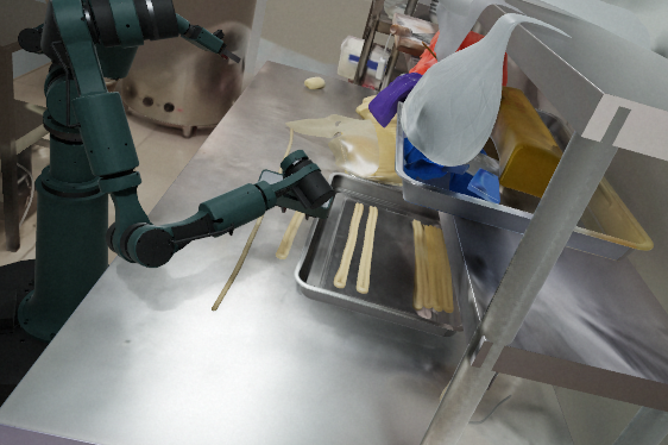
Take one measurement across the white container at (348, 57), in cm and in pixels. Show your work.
Physical span: about 19.3 cm
Opposite edges: (343, 77), (354, 37)
Span in pixels = sqrt((354 - 343)^2 + (77 - 37)^2) = 41 px
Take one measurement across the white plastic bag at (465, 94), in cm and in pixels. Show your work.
Physical span: about 21.9 cm
Opposite edges: (421, 152), (526, 16)
Span in pixels = sqrt((526 - 421)^2 + (152 - 16)^2) = 172 px
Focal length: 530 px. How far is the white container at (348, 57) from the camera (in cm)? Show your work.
Distance = focal length * physical span / span in pixels = 530 * 19.3 / 41 = 249.5 cm
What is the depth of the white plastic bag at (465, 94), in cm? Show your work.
Distance = focal length * physical span / span in pixels = 530 * 21.9 / 172 = 67.5 cm
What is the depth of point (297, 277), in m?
0.973
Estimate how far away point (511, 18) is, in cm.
67.0
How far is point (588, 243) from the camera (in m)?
0.771
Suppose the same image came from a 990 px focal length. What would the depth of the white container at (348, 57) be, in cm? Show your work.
Distance = focal length * physical span / span in pixels = 990 * 19.3 / 41 = 466.0 cm
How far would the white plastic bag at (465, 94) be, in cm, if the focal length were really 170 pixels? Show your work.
Distance = focal length * physical span / span in pixels = 170 * 21.9 / 172 = 21.6 cm
